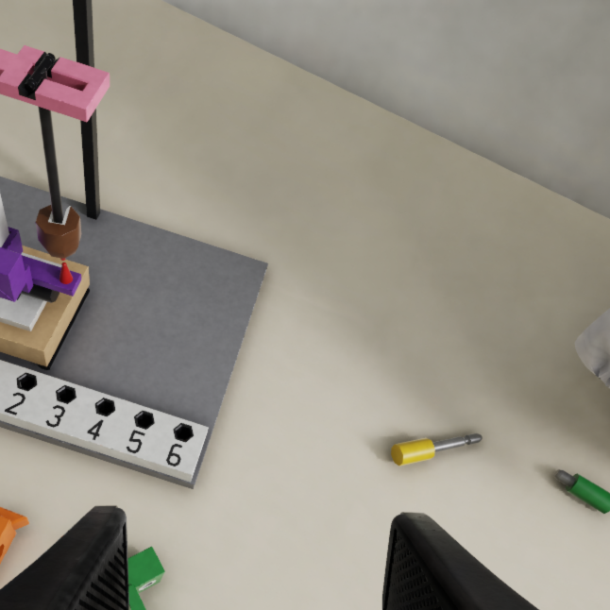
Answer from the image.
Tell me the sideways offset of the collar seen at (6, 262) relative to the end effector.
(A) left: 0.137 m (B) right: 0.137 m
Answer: A
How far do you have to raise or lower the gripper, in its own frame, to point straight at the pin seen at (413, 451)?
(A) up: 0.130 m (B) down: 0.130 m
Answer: B
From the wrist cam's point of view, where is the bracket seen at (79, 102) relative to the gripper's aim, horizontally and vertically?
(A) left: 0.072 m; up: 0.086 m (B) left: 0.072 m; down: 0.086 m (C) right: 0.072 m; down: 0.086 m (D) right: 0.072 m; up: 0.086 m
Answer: A
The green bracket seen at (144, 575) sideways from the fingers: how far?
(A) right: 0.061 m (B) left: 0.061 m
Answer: B
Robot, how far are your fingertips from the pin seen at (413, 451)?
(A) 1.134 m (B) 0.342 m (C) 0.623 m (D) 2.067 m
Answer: B
